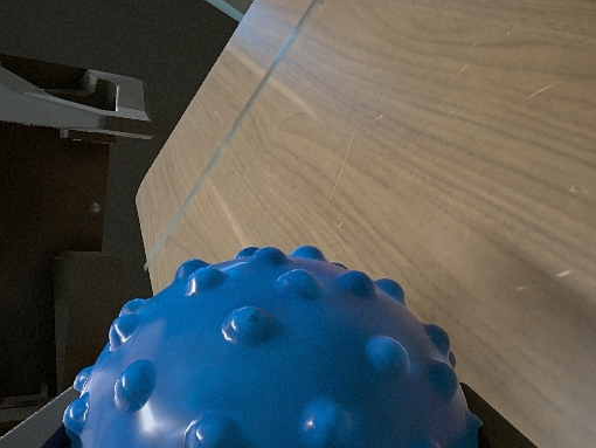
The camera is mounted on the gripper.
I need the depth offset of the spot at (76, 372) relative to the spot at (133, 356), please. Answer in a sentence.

Relative to the camera, the spot at (76, 372) is deeper than the spot at (133, 356) by 15.6 cm.

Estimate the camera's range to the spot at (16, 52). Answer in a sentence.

The scene depth at the spot at (16, 52) is 181.5 cm.

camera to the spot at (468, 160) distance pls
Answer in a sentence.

The scene depth at the spot at (468, 160) is 32.5 cm.

